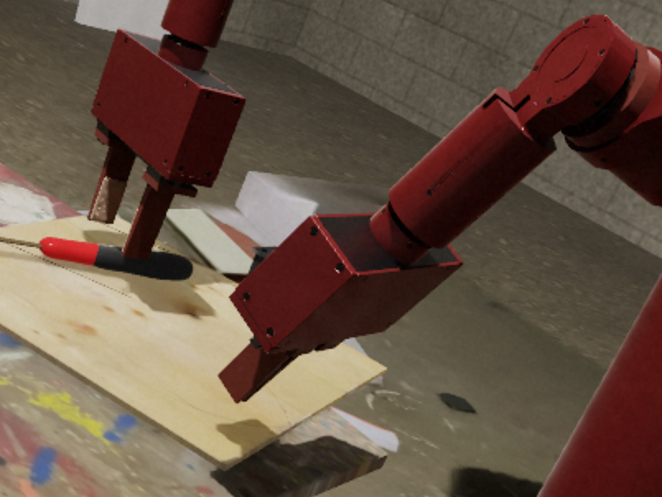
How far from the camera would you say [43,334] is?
31.24 inches

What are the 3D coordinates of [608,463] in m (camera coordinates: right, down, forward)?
(0.202, 0.158, 0.861)

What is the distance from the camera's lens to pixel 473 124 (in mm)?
643

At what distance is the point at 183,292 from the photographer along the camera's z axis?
984 mm

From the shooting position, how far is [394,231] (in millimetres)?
671

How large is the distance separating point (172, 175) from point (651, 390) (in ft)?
1.244

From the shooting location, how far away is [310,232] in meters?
0.638

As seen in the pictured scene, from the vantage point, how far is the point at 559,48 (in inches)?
25.37

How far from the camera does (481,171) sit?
64.1 centimetres

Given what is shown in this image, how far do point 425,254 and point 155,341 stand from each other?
0.250m

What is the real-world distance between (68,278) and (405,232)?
1.134 feet

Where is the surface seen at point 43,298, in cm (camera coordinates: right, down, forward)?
(-21.5, 3.7, 85.1)

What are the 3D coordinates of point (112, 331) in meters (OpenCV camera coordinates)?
(-0.162, 0.061, 0.847)

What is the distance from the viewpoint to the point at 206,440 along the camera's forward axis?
0.747m

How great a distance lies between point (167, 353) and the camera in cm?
85.1

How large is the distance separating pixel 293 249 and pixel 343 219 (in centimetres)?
3.7
